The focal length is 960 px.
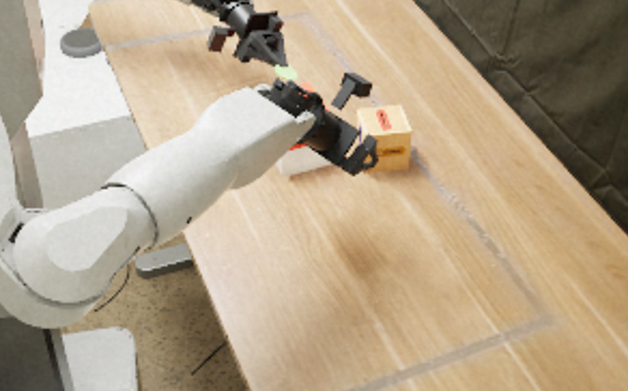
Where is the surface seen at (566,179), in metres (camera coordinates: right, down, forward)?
(0.463, -0.029, 1.742)

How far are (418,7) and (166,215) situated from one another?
122.0 centimetres

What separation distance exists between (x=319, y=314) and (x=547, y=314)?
0.355 metres

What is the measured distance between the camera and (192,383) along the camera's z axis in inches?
97.84

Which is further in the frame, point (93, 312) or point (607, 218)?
point (93, 312)

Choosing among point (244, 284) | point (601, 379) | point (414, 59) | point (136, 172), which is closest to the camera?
point (136, 172)

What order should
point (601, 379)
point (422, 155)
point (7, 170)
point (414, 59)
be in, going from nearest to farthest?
point (7, 170) → point (601, 379) → point (422, 155) → point (414, 59)

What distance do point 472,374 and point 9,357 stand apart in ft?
2.990

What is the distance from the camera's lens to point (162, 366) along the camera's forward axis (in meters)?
2.527

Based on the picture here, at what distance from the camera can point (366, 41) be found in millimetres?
2091

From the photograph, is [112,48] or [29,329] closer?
[29,329]

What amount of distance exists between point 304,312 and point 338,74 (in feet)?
2.162

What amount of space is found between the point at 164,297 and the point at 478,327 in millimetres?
1396

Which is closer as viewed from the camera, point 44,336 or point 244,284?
point 244,284

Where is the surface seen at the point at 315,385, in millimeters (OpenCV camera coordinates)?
(3, 271, 1398)

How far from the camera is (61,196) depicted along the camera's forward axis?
2946 millimetres

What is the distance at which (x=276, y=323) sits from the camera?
148.6 cm

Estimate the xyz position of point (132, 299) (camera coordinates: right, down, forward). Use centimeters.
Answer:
(-49.3, 28.3, 269.9)

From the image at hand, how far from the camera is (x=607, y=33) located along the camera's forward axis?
5.212 feet

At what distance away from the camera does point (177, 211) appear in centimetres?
116.4

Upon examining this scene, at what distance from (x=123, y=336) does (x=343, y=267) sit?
0.886 metres

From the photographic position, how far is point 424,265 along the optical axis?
157.8 cm

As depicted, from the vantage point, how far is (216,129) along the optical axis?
125.4cm
